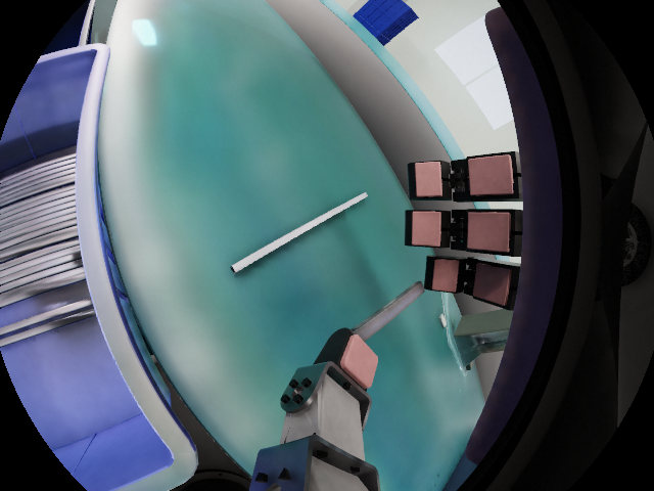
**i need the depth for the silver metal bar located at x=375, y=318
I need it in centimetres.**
13.5

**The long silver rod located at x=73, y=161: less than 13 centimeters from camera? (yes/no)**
No

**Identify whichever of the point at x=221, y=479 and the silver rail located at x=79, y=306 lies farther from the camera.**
point at x=221, y=479

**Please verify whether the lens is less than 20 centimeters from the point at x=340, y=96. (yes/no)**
No

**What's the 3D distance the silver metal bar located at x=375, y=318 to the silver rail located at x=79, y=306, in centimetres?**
30.8

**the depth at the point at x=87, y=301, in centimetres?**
16.2

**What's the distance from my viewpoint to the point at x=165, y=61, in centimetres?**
15.9

